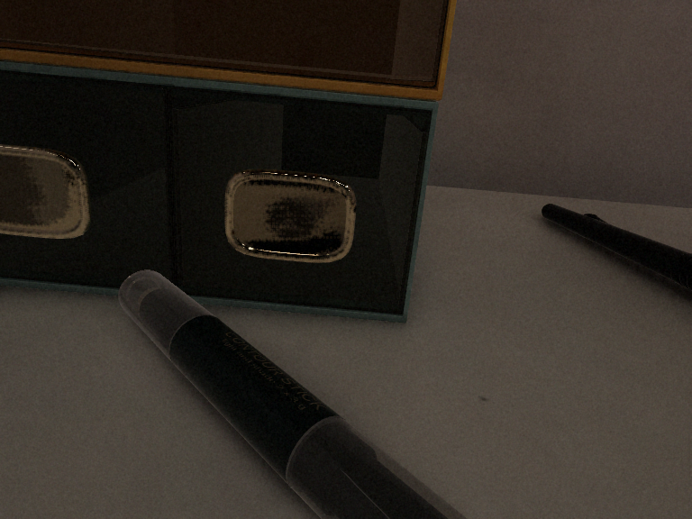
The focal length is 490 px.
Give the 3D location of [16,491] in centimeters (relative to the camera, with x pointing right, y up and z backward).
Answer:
(-6.2, -4.4, -9.3)

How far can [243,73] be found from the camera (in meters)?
0.143

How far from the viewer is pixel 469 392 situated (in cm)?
13.6

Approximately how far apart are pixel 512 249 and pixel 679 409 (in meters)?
0.135

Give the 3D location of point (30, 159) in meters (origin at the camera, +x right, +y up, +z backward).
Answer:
(-0.091, 0.029, -0.141)

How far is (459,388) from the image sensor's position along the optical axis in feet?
0.449

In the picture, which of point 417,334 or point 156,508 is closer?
point 156,508

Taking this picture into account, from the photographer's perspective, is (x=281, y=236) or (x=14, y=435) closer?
(x=14, y=435)

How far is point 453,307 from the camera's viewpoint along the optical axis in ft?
0.613

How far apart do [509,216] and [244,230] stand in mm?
233

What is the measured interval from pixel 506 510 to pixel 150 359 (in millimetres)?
98

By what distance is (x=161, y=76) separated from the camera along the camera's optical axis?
144 mm

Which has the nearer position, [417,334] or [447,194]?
[417,334]

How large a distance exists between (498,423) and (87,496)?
9.4 cm

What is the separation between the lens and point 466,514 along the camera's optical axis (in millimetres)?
97

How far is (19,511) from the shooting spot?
0.089 m

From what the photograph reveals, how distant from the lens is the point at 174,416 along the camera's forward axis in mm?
116
